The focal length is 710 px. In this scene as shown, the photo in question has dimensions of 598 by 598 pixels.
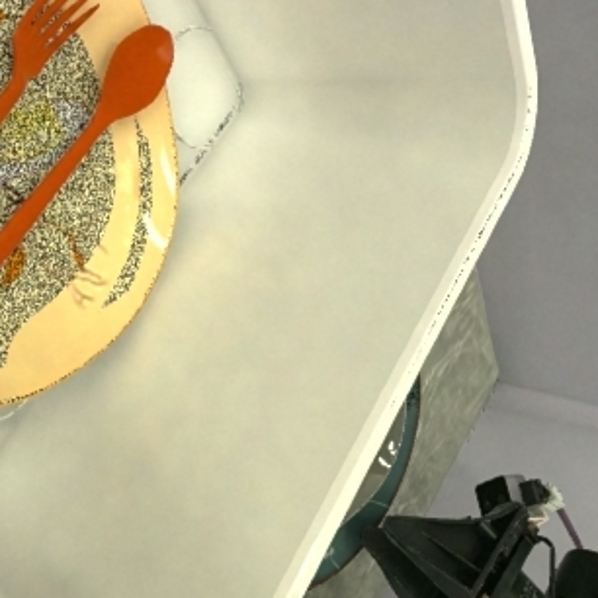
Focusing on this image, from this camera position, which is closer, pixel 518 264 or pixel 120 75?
pixel 120 75

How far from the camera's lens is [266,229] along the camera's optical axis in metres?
0.374

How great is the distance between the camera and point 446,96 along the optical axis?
1.228 feet

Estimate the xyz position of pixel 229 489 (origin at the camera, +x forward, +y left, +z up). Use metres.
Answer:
(0.295, 0.030, -0.082)

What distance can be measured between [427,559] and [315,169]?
0.993 feet

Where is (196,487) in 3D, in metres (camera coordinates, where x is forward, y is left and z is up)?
(0.299, 0.045, -0.082)

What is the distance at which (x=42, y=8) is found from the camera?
305mm

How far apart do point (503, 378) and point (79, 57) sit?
2.370ft

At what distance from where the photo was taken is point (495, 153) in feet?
1.196

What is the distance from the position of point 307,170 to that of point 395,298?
99mm

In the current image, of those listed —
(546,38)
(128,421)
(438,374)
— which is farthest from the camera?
(438,374)

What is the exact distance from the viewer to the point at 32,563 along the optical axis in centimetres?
29.5

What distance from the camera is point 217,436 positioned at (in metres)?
0.311

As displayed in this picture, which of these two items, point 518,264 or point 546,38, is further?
point 518,264

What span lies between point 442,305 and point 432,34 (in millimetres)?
130

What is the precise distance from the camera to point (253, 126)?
42.1 centimetres

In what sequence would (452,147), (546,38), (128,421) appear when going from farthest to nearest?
(546,38)
(452,147)
(128,421)

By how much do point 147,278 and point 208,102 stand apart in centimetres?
11.5

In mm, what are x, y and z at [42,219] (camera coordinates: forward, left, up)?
(320, 117, 36)

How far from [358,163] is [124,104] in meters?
0.126

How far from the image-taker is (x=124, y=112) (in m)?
0.329

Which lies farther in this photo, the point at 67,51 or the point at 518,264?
the point at 518,264

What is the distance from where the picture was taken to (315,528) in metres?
0.277
